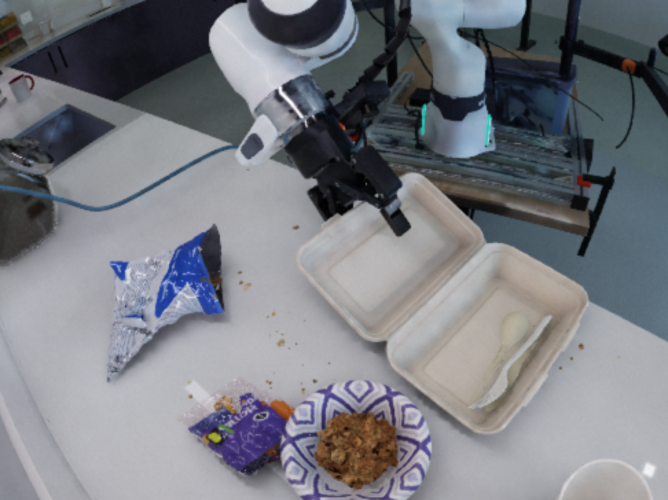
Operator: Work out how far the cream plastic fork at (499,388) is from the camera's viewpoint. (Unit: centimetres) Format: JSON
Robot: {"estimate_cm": 41.7}
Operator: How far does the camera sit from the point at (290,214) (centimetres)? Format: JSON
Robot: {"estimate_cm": 69.2}
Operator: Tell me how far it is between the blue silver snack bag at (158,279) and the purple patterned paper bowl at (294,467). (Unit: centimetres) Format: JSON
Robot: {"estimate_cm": 31.5}
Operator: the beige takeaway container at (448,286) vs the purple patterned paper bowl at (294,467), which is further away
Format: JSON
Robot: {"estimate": "beige takeaway container"}
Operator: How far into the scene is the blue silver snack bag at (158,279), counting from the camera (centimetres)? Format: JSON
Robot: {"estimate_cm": 54.5}
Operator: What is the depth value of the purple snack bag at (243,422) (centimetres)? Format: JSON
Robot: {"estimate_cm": 39.9}
